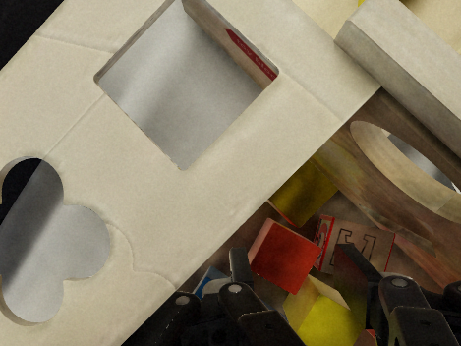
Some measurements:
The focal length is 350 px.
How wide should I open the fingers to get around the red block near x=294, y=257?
Approx. 2.6 cm.

